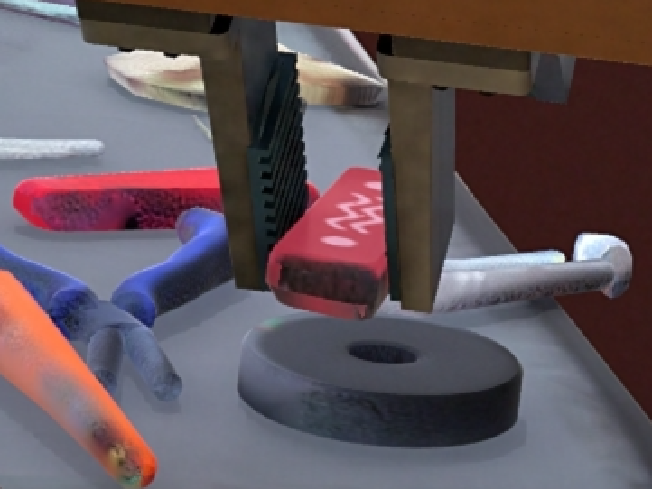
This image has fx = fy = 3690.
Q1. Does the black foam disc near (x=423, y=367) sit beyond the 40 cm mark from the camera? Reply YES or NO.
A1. YES

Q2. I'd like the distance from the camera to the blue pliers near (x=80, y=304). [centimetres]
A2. approximately 84.3 cm

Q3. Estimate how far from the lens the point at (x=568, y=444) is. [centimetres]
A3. approximately 81.6 cm

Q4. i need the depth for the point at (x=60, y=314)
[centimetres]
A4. approximately 84.4 cm

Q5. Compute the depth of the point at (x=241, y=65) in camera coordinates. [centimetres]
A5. approximately 64.0 cm

